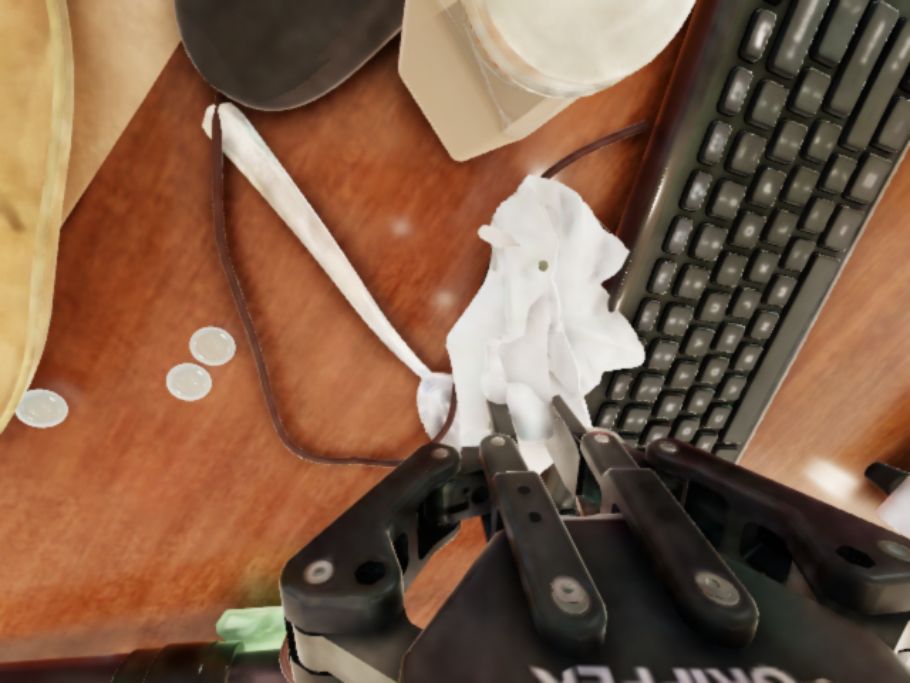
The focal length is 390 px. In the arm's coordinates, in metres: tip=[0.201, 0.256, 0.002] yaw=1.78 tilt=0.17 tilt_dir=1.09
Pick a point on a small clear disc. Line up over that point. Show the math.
Small clear disc: at (54, 409)
Spot straight below the gripper: (493, 369)
Offset right in the picture: about -0.203 m
Offset up in the picture: about 0.001 m
Picture right, in the arm's axes = (cos(yaw), sin(yaw)) = (cos(1.78), sin(1.78)) = (-0.208, 0.978)
Picture up, in the arm's axes = (-sin(yaw), cos(yaw)) = (-0.978, -0.208)
Move = offset right * picture right + offset up * picture up = -0.203 * (-0.208, 0.978) + 0.001 * (-0.978, -0.208) = (0.041, -0.199) m
New position = tip + move = (0.201, 0.256) + (0.041, -0.199) = (0.242, 0.057) m
Length of the move = sqrt(0.041^2 + (-0.199)^2) = 0.203 m
Lined up before moving (within 0.02 m)? 0.203 >= 0.02, so no
